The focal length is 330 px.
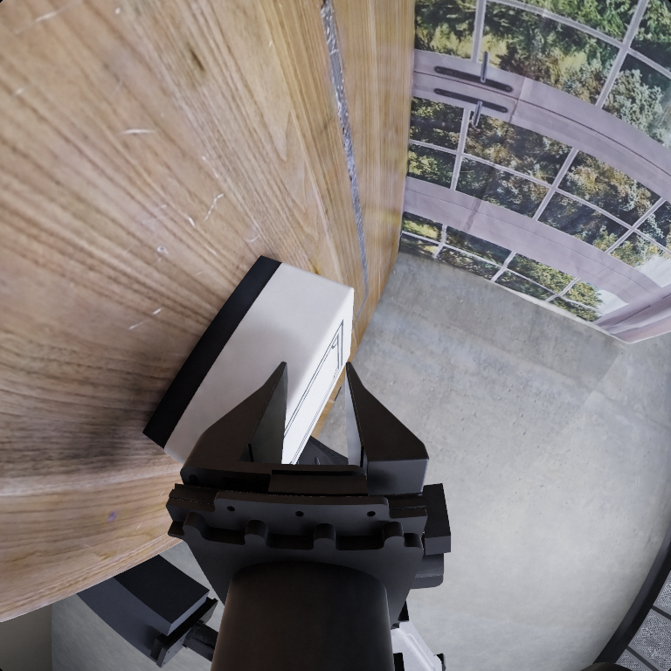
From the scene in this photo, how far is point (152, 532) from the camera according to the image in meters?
0.223

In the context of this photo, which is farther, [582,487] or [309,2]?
[582,487]

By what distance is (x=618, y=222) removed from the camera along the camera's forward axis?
0.460 metres

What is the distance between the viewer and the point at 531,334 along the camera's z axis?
94.1 cm

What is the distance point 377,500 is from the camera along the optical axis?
81 mm

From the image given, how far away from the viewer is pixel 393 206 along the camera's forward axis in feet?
2.203

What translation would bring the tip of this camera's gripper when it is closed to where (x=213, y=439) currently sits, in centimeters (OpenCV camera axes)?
(-3.3, 1.7, -6.8)

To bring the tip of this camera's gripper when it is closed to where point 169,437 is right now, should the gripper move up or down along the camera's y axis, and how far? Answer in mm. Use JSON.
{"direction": "down", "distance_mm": 45}

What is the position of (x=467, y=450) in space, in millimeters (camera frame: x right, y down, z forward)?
(397, 344, 881)

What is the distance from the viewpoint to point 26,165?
0.209 ft

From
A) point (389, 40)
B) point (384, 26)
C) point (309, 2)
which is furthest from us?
point (389, 40)

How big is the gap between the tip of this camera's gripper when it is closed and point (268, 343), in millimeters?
51

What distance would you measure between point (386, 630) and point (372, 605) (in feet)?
0.034

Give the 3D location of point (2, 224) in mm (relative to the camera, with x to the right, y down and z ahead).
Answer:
(-113, -38, 64)

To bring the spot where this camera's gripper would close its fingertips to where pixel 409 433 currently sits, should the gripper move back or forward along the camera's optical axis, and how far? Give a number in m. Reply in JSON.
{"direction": "back", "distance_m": 0.063}

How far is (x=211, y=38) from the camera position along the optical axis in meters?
0.104

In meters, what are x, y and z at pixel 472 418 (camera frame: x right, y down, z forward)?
(0.412, 0.249, 0.903)

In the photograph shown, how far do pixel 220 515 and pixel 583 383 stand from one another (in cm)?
119.1

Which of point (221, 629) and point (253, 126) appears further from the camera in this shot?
point (253, 126)

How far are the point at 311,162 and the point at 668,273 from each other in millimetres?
818

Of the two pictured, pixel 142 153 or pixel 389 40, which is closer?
pixel 142 153

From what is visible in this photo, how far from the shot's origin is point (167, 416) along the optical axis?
186mm

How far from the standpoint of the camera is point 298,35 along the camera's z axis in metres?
0.153

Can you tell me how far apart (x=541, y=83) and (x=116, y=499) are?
679 millimetres

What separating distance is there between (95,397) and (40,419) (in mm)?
35

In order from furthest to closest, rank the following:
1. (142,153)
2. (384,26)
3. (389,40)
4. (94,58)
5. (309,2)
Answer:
(389,40) → (384,26) → (309,2) → (142,153) → (94,58)

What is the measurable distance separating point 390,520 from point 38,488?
0.170 metres
